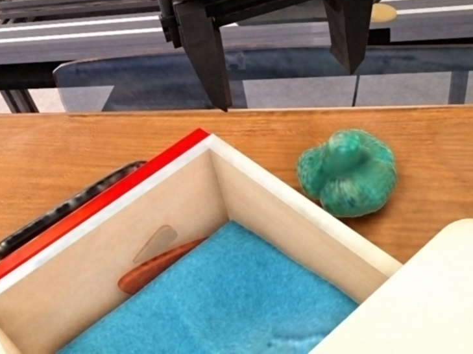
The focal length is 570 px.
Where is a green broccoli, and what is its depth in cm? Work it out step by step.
Position in the image: (341, 182)
Opposite edges: (312, 199), (390, 149)
Span in the image = sqrt((390 - 312)**2 + (199 - 149)**2) = 93 px
Actual span ~ 4.7 cm
Distance from the camera = focal length * actual span / span in the image = 570 * 4.7 / 93 = 28.8 cm
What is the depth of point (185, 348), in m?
0.222
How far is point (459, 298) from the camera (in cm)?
14.3
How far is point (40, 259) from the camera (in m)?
0.205
